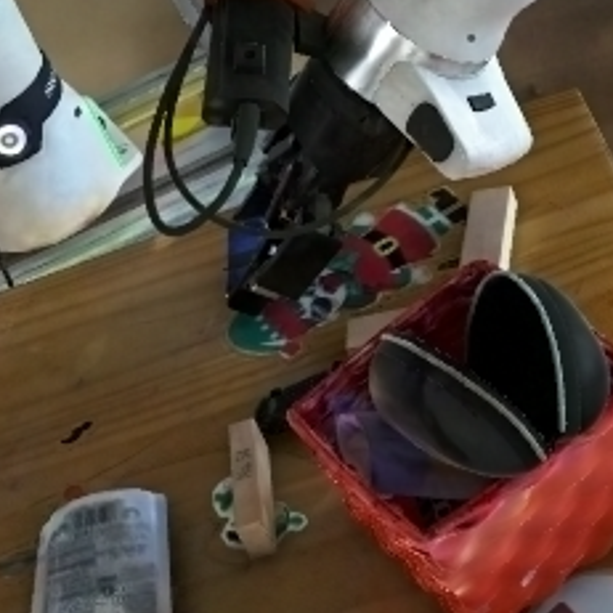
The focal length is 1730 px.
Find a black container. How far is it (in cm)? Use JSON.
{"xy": [452, 409], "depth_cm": 72.4}
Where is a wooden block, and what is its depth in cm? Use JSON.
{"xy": [261, 497], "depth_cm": 89.0}
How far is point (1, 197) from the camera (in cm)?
153.2
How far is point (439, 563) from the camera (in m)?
0.756
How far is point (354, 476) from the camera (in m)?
0.791
